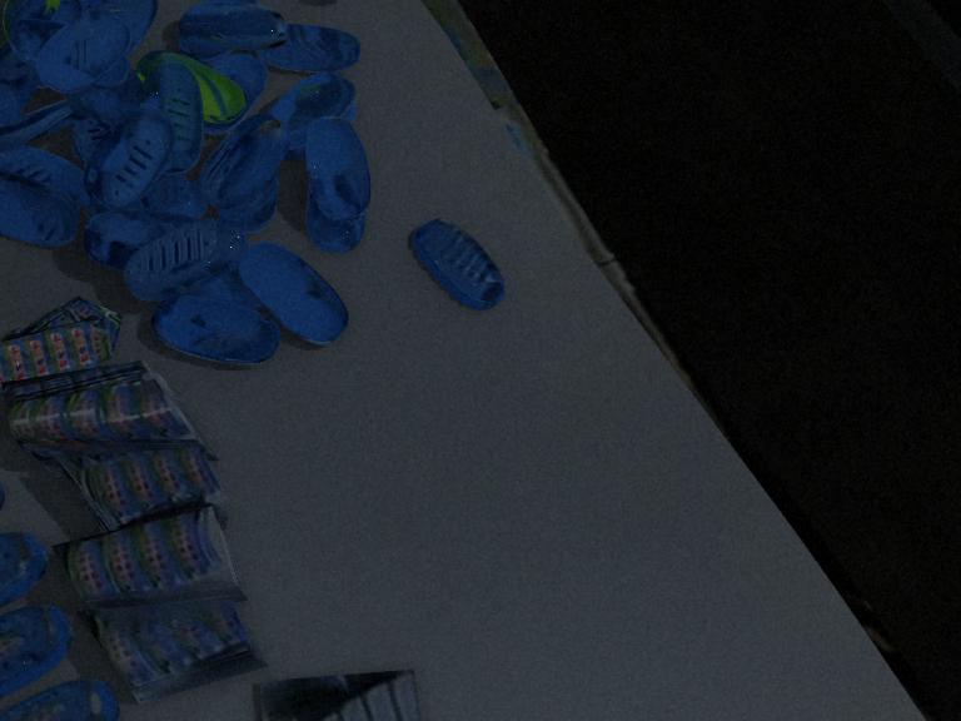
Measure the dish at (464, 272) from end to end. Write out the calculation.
Physical size ≈ 10.7 cm
Edge pixels: (421, 226), (497, 302)
Size in the image = √((497 − 421)² + (302 − 226)²) = 107 px
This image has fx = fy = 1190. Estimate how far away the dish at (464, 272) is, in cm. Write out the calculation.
Distance from the camera = focal length × physical size / size in the image = 1190 × 10.7 / 107 = 119.0 cm
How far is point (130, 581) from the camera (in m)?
0.89
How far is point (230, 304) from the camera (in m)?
1.08
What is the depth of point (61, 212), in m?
1.10
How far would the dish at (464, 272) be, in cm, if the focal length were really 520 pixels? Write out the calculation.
Distance from the camera = focal length × physical size / size in the image = 520 × 10.7 / 107 = 52.0 cm
